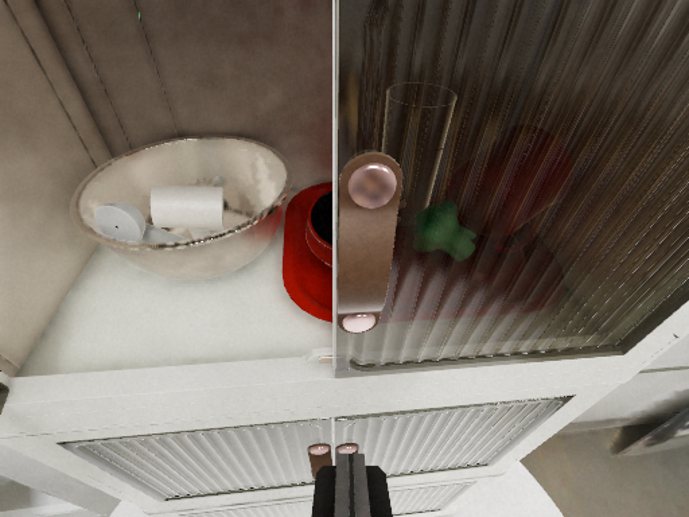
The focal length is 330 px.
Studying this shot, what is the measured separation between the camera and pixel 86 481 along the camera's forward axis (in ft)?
0.98

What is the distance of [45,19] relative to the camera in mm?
285

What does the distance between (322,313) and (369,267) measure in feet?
0.52

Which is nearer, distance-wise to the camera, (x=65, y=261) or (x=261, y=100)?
(x=65, y=261)

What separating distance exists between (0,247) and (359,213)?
27.7 centimetres

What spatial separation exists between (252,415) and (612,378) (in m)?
0.27

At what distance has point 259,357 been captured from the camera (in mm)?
257

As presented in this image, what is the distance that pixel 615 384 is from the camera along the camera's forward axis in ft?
0.85

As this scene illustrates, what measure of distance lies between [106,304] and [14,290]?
0.197ft

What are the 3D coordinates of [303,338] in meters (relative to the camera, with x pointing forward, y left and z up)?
(0.270, 0.033, -0.065)

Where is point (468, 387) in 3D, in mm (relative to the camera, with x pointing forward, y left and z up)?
(235, -88, -91)

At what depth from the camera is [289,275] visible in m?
0.30

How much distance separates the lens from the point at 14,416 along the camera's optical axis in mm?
203

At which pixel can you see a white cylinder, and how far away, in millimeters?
(193,206), 256 millimeters

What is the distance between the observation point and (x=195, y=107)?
345 millimetres

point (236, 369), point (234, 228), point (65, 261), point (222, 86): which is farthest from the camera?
point (222, 86)

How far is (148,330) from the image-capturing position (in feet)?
0.89

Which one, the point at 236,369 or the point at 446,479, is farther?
the point at 446,479
